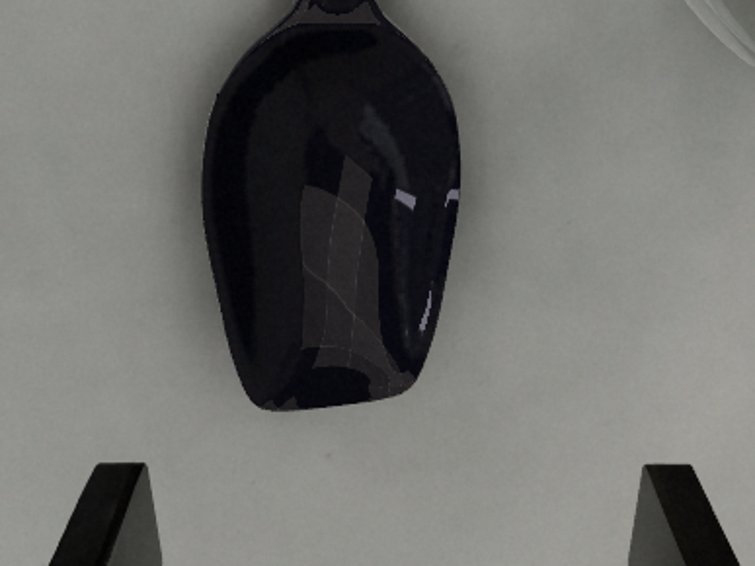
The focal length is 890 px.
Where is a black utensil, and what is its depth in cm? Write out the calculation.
Pixel: (344, 174)
Edges: (200, 191), (460, 191)
Apparent size = 460 - 200 = 260 px
Actual size ≈ 5.4 cm
Distance = focal length * actual size / apparent size = 890 * 5.4 / 260 = 18.5 cm
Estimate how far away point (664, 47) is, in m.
0.205
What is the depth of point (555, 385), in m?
0.270
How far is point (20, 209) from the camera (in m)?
0.182
